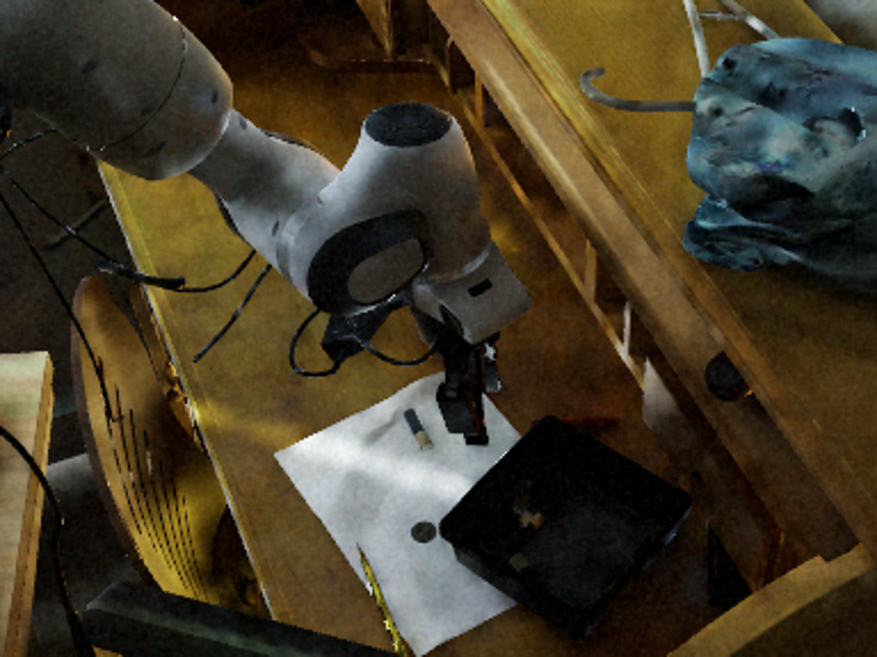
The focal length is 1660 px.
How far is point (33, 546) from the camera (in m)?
1.640
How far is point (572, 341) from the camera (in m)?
1.732
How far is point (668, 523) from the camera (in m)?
1.502
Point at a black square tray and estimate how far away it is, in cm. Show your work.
Position in the image: (590, 550)
Opposite edges: (488, 469), (641, 576)
Apparent size = √((641 − 488)² + (576 − 469)²) = 187 px
True size ≈ 17.7 cm
Depth = focal length × true size / apparent size = 1660 × 17.7 / 187 = 157.1 cm
